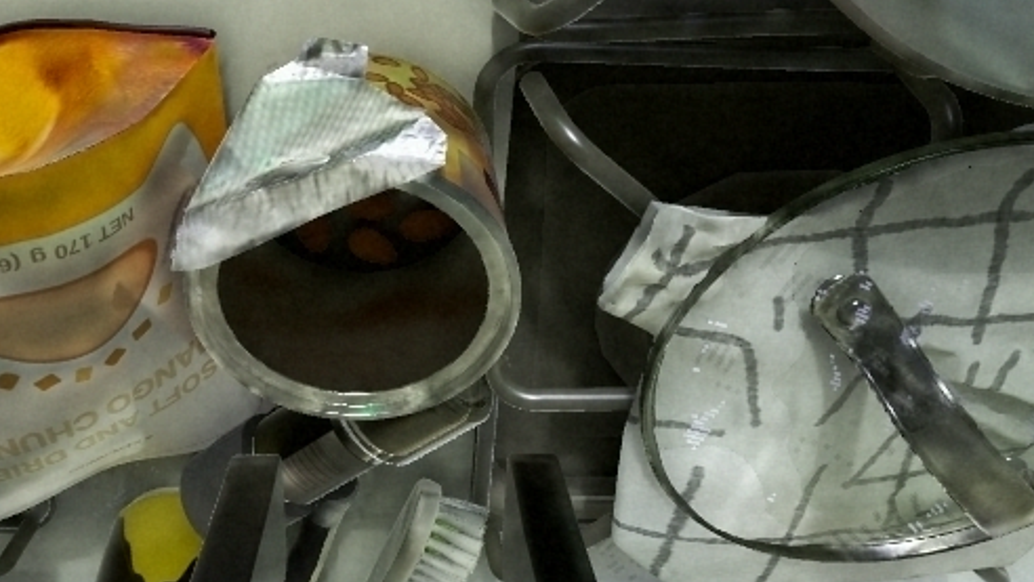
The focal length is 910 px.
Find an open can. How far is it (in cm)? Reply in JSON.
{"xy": [364, 341], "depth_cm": 27.7}
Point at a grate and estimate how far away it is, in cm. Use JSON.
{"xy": [633, 55], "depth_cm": 25.7}
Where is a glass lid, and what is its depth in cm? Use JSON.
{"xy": [900, 366], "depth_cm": 23.6}
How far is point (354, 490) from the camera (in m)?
0.354
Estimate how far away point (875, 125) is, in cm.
29.7
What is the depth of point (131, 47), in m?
0.239
